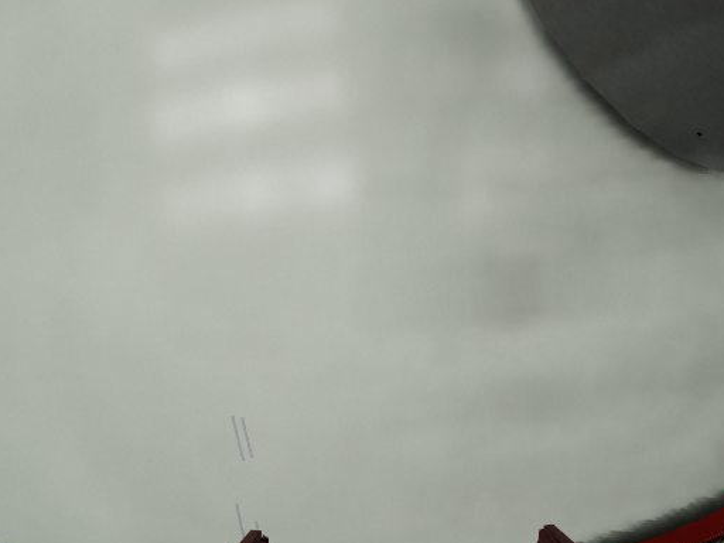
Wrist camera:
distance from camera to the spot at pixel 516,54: 40.2 cm.
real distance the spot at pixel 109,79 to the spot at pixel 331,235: 33.5 cm.
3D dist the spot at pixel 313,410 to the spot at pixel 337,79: 37.0 cm.
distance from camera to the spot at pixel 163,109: 42.4 cm.
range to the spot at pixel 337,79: 41.5 cm.
